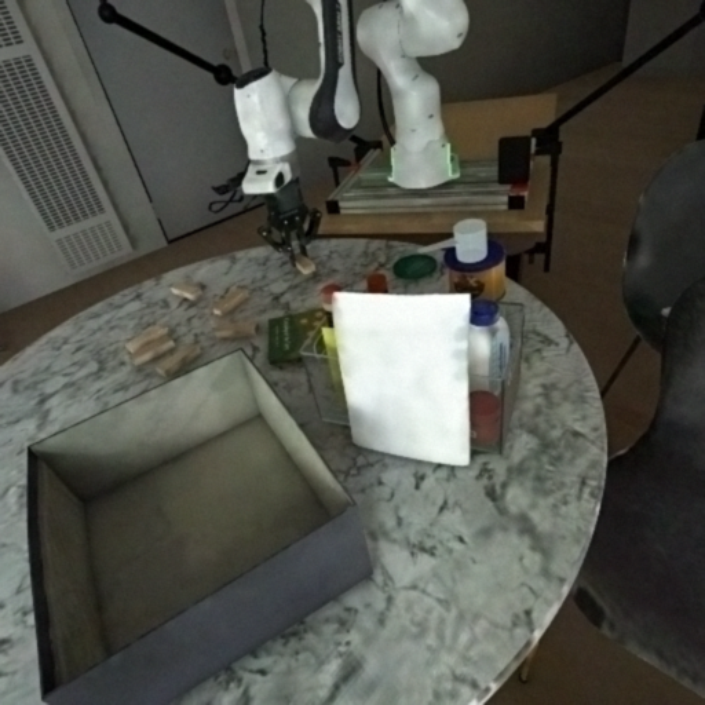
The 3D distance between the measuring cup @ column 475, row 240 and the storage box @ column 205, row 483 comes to 486 millimetres.
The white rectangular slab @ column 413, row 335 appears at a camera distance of 508 millimetres.
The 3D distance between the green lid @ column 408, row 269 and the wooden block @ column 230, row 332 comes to 362 millimetres.
